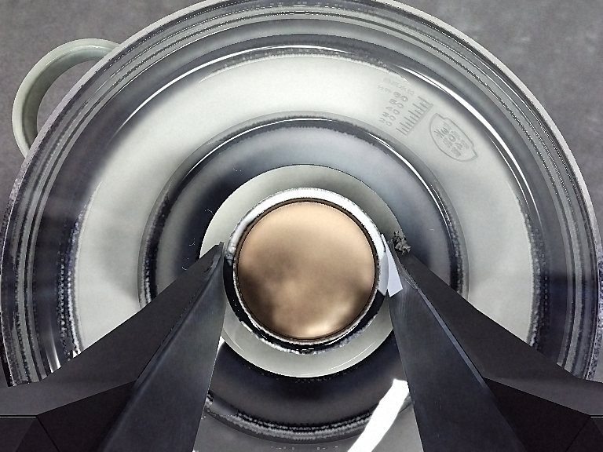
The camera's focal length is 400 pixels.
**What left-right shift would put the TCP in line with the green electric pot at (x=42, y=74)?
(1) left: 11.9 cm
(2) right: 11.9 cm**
1

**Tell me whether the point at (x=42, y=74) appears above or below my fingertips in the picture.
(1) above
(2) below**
1

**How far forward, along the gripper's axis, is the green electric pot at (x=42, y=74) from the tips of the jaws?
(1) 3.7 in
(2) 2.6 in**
1

